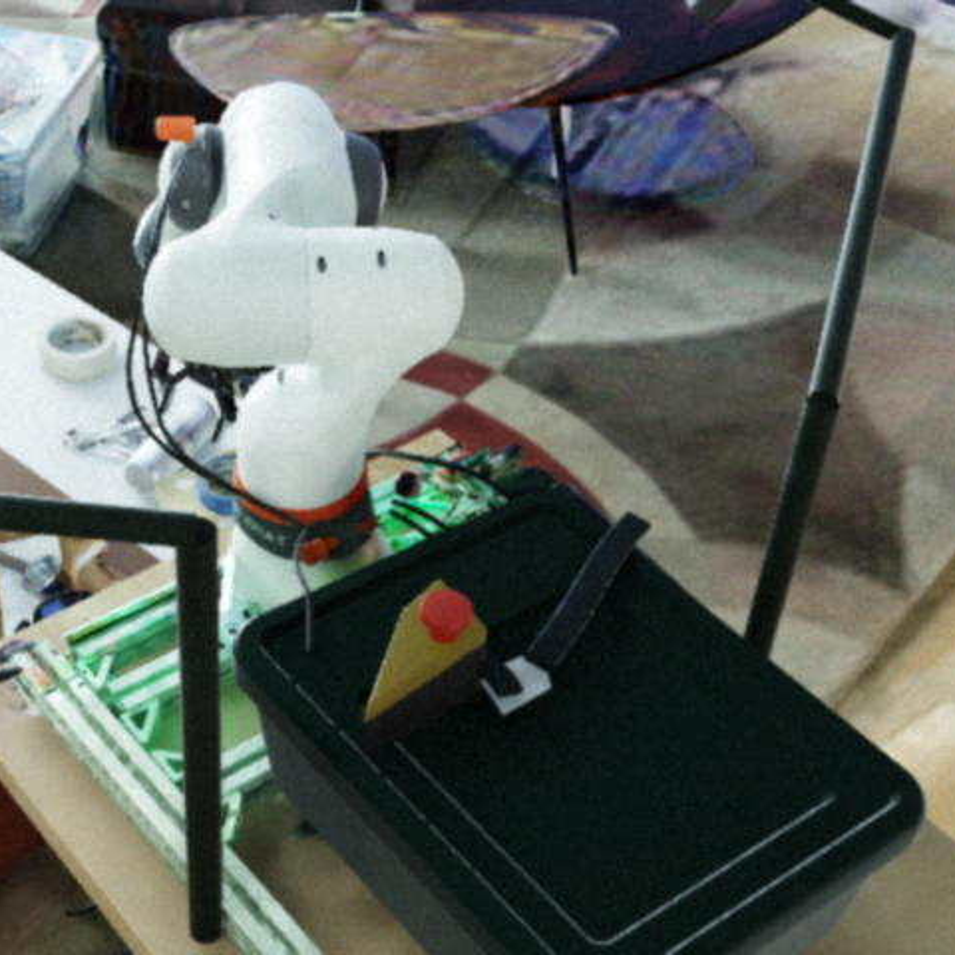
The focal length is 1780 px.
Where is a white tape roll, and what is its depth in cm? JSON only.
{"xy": [52, 361], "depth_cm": 242.2}
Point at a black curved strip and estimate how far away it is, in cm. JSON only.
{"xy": [585, 581], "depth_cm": 141.8}
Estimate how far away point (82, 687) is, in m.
1.561
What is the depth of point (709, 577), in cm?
275.4
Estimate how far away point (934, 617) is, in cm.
272.5
